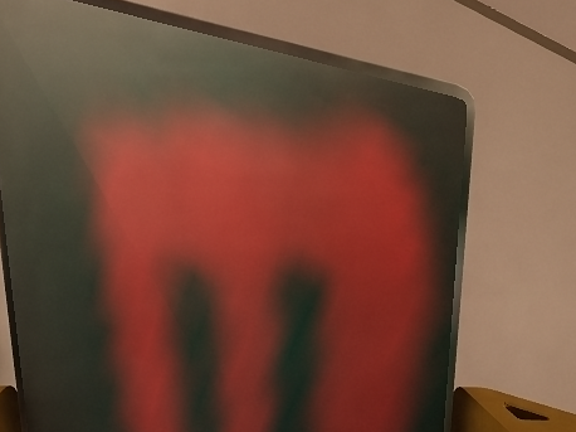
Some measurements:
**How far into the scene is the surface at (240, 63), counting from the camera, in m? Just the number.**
0.071

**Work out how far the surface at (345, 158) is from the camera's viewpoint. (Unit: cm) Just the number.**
7.5

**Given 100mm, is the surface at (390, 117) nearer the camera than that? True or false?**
True.

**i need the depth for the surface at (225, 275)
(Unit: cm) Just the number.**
7.7

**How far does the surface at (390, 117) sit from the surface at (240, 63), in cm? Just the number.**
2.3

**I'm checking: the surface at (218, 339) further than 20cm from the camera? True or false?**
False.

